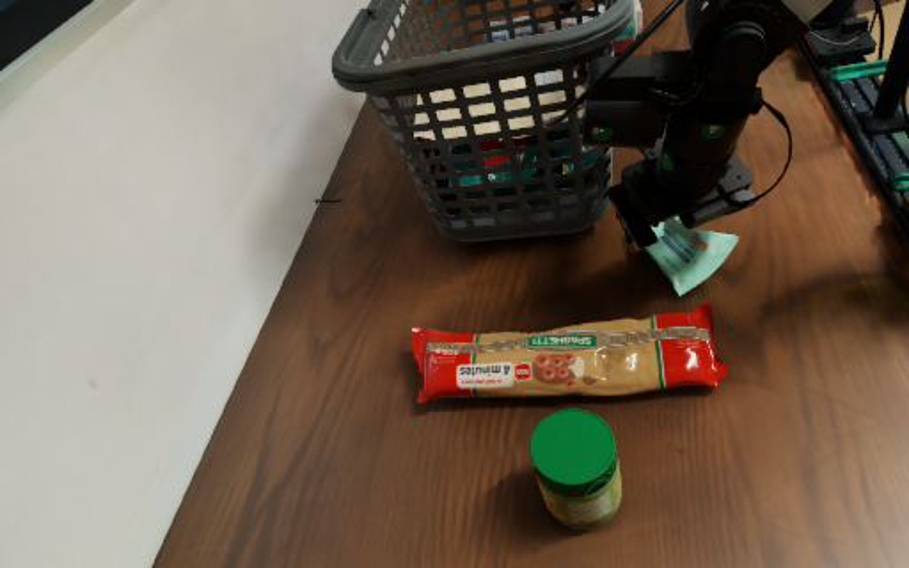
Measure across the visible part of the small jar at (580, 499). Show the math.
Real size: about 6.0 cm
Opposite edges: (546, 505), (621, 493)
Apparent size = sqrt((621 - 546)^2 + (505 - 493)^2) = 76 px
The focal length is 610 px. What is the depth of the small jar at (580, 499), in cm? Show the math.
Distance = focal length * real size / apparent size = 610 * 6.0 / 76 = 48.2 cm
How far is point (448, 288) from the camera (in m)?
0.750
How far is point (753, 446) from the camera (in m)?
0.517
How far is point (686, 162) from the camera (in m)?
0.517
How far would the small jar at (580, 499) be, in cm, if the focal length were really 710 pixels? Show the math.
Distance = focal length * real size / apparent size = 710 * 6.0 / 76 = 56.1 cm
